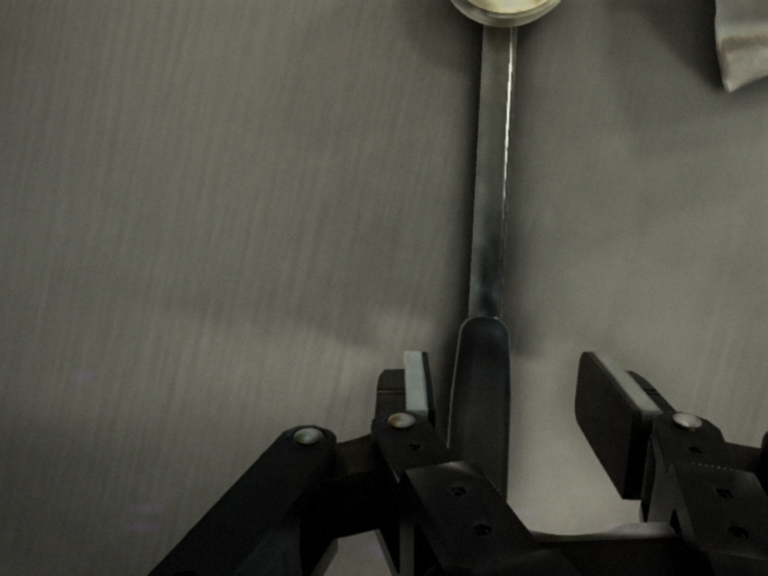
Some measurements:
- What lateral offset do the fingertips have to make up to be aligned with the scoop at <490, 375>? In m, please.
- Left 0.001m
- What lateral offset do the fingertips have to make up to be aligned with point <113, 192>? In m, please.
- Left 0.125m
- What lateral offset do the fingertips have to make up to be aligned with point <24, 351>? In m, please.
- Left 0.158m
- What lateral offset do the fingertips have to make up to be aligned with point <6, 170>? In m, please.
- Left 0.163m
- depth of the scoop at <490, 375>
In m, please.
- 0.179m
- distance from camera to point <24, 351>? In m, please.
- 0.208m
